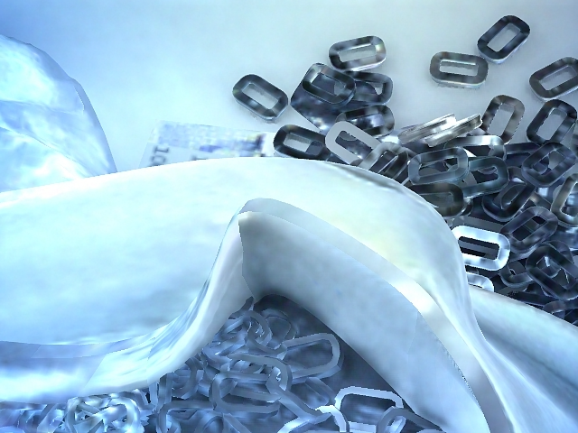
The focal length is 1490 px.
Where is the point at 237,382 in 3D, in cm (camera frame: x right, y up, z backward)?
(-1.1, -3.6, -32.2)

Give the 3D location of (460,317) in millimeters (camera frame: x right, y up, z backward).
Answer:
(32, -19, -279)

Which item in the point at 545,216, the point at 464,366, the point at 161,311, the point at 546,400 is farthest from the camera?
the point at 545,216

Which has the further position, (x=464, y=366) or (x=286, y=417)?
(x=286, y=417)

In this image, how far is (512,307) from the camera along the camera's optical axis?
1.147 ft

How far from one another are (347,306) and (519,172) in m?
0.100

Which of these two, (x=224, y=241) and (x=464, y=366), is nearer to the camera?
(x=464, y=366)

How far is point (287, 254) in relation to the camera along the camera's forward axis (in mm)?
309

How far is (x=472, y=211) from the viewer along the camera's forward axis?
0.387 meters

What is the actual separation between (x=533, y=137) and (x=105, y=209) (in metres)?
0.129

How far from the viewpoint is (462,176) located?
377 millimetres

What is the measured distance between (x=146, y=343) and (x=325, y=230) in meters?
0.041

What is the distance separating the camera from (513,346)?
33.1 centimetres

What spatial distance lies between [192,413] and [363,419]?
0.037m

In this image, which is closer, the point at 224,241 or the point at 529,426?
the point at 529,426

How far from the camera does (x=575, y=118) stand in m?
0.397

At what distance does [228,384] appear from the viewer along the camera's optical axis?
319mm

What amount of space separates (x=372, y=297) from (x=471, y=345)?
27mm

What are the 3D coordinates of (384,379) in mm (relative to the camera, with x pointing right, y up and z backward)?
(21, -36, -325)

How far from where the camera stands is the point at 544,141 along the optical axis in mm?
394

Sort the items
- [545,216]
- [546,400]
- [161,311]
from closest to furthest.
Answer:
[161,311], [546,400], [545,216]

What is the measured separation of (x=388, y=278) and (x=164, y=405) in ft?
0.209

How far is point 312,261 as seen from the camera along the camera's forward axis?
30.2 centimetres
